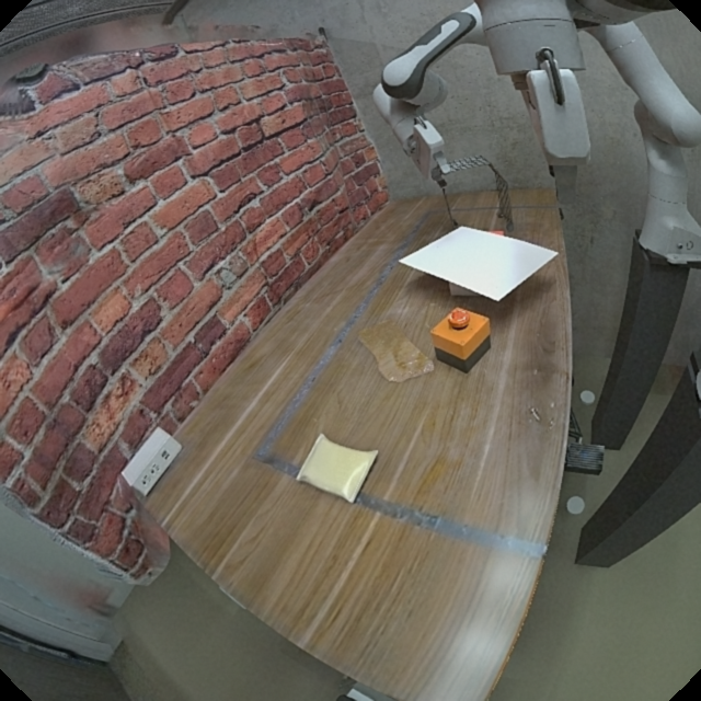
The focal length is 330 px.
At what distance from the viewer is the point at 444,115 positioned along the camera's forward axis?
101.5cm

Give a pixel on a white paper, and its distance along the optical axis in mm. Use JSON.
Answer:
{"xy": [468, 248], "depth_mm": 659}

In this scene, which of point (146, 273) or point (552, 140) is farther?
point (146, 273)

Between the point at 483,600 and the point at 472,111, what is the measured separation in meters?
1.41

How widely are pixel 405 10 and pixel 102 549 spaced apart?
1.84 metres

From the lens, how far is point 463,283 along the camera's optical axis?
564mm

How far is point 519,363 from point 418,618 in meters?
0.41

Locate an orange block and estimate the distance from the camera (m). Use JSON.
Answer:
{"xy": [456, 331], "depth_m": 0.503}

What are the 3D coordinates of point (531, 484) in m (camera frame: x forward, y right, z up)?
(0.341, 0.227, -0.168)

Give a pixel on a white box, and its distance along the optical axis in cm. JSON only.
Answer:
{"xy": [164, 449], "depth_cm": 56.6}

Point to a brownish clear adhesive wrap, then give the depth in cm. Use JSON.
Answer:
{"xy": [382, 342], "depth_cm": 64.9}

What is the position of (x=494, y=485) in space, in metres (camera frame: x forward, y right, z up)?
(0.361, 0.182, -0.171)

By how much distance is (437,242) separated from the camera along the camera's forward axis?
725mm

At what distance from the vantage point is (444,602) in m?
0.27

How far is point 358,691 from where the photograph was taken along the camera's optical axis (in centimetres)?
52.5

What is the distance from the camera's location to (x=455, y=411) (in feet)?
1.54

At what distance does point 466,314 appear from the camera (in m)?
0.50

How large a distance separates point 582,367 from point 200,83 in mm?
1913

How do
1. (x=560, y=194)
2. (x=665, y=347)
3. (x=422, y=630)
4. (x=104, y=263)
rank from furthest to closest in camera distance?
1. (x=665, y=347)
2. (x=104, y=263)
3. (x=422, y=630)
4. (x=560, y=194)

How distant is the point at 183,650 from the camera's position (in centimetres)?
88.3

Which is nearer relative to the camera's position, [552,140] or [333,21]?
[552,140]
